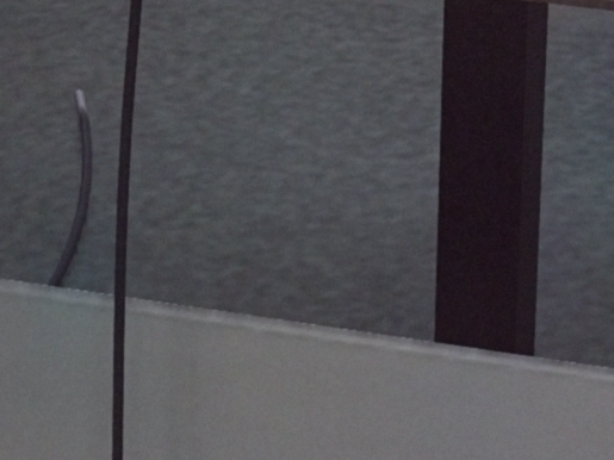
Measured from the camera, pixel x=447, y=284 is 2.35 m away.
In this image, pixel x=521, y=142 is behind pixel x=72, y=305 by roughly 0.54 m.
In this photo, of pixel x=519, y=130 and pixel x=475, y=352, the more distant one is pixel x=519, y=130.
